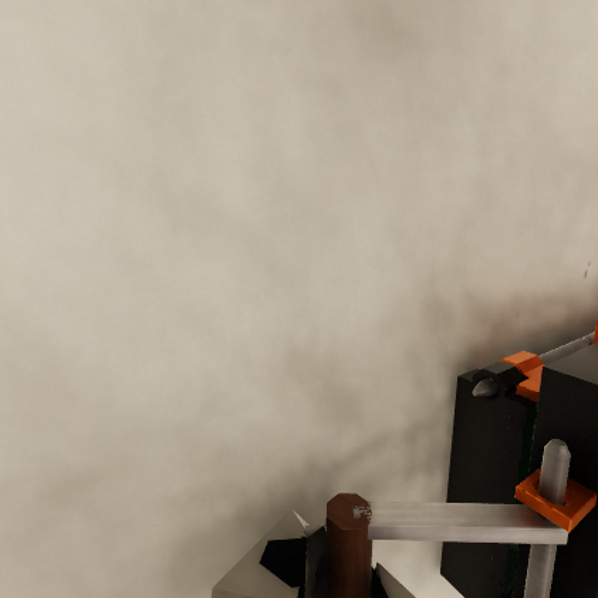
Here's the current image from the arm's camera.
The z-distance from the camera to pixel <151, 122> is 76 mm.
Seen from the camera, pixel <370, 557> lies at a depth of 108 mm.
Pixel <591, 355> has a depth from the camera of 117 mm.
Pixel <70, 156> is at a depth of 71 mm.
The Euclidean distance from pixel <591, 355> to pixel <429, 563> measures 123 mm.
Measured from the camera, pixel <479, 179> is 138 mm away.
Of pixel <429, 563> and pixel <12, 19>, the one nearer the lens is pixel <12, 19>.
